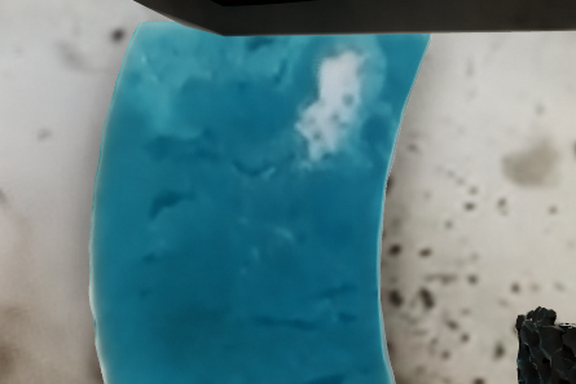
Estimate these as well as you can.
I'd like the distance from the camera to point <434, 376>. I need it in centimetres.
About 18 cm.

Euclidean distance, fingertips → point <379, 106>? I need it in centimetres.
About 7 cm.

Relative to where the hand is now, is point <434, 376> left or right?
Right.

In this camera frame, is point <434, 376> above or below where the gripper is pointing, i.e. should it move up or down?
Down.

